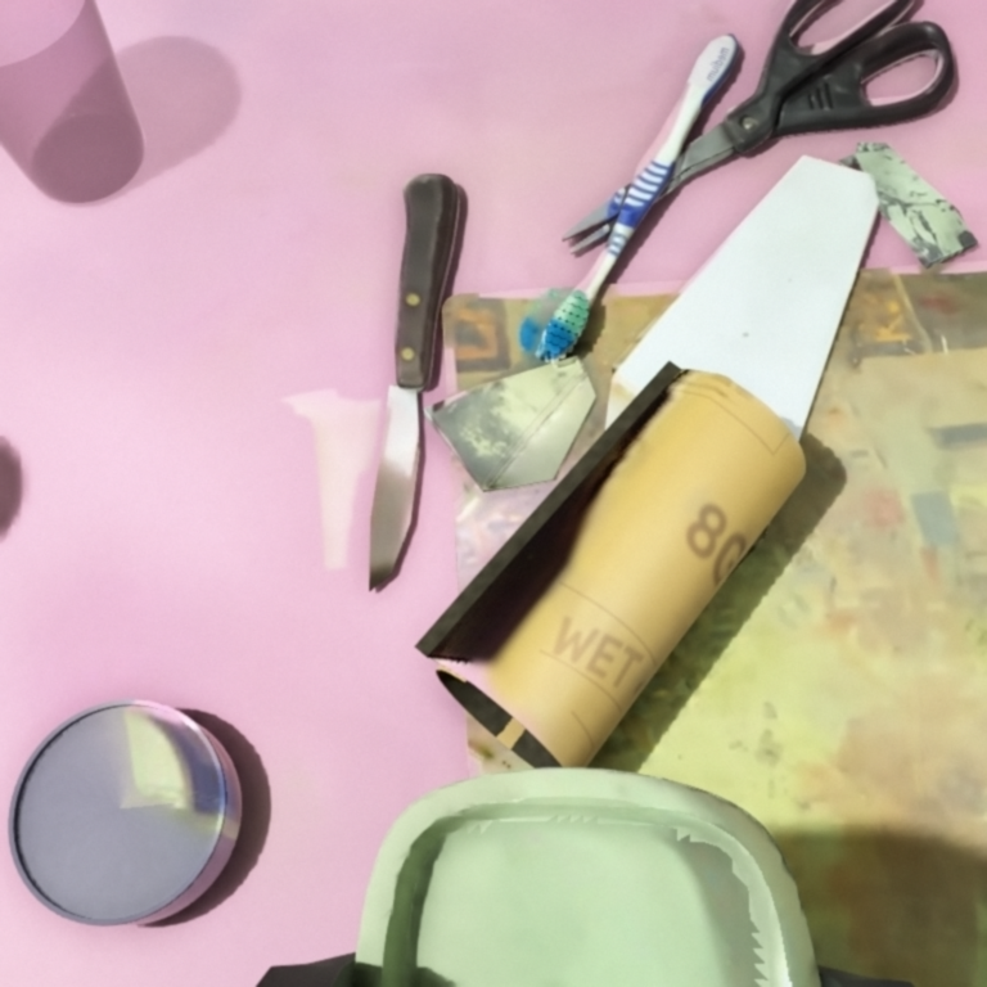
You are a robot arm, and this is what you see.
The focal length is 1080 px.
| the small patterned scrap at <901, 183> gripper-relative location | Right 5.7 inches / up 9.8 inches / forward 8.2 inches |
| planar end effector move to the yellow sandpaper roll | Right 0.7 inches / up 3.7 inches |
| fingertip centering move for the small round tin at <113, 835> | Left 5.6 inches / up 0.0 inches |
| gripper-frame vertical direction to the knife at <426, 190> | Up |
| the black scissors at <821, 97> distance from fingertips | 14.9 inches |
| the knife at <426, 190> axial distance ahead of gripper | 7.8 inches |
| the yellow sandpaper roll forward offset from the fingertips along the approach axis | 4.2 inches |
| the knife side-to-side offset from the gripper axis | Left 2.1 inches |
